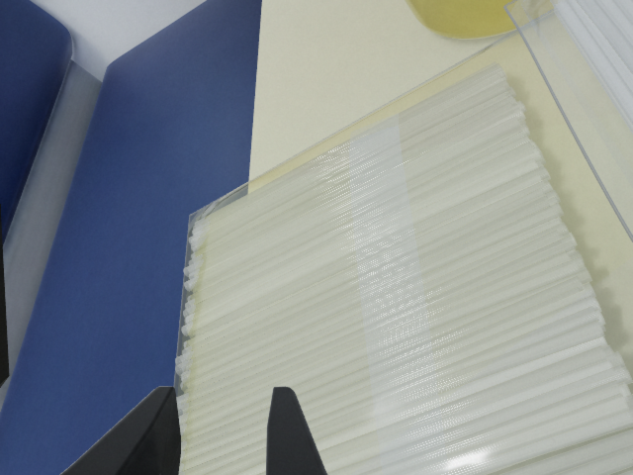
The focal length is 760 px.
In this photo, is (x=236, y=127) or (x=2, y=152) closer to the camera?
(x=236, y=127)

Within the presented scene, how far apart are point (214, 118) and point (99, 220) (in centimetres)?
25.2

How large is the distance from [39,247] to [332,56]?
0.980 metres

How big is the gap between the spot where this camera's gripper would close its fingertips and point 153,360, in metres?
0.847

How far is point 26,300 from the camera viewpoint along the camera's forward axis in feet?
4.179

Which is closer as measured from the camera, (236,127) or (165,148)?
(236,127)

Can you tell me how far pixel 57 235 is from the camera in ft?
4.300

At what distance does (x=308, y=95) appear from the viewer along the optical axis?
506 millimetres

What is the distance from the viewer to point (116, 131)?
1.424 metres

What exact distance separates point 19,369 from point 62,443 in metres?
0.216

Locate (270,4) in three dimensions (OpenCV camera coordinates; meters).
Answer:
(-0.037, -0.190, 0.622)

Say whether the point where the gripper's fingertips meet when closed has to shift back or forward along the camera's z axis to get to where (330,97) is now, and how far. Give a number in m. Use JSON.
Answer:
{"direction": "forward", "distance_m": 0.358}

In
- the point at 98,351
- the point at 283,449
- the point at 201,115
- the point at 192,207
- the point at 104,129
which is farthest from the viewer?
the point at 104,129

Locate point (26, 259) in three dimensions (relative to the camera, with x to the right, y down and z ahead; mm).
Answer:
(-500, 38, 1314)

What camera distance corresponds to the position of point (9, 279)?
4.161 feet

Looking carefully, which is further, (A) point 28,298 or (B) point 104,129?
(B) point 104,129

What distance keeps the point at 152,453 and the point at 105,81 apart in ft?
5.242

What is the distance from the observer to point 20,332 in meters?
1.235

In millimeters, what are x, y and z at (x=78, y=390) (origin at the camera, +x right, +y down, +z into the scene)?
(-312, 201, 1002)

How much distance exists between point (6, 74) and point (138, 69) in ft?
0.844

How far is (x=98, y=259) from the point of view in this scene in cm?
117.5

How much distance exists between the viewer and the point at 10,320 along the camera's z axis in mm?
1232

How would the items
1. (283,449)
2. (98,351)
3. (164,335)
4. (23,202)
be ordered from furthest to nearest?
(23,202), (98,351), (164,335), (283,449)

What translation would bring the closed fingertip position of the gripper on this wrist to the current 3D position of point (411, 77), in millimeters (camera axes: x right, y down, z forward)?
(72, -125, 321)

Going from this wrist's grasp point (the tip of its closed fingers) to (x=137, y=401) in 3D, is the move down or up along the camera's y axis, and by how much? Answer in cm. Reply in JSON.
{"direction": "down", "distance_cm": 16.6}

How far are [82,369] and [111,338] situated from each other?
55 millimetres

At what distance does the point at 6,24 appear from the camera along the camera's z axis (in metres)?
1.461
